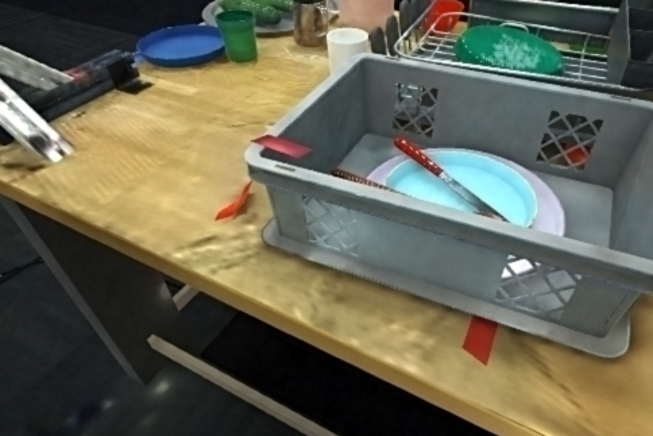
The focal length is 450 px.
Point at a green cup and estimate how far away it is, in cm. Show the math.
Position in the image: (239, 35)
Edge pixels: (234, 9), (238, 61)
Size in pixels = sqrt((238 - 234)**2 + (61 - 9)**2) = 52 px
True size ~ 10.2 cm
Depth = focal length * true size / size in pixels = 450 * 10.2 / 52 = 88.3 cm
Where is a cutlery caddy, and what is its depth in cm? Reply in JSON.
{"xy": [641, 41], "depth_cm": 59.2}
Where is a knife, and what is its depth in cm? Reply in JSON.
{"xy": [463, 193], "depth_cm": 55.5}
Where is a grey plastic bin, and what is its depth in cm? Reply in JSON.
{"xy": [636, 240], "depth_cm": 42.3}
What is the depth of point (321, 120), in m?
0.550
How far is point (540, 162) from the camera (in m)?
0.622
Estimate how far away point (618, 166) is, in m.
0.568
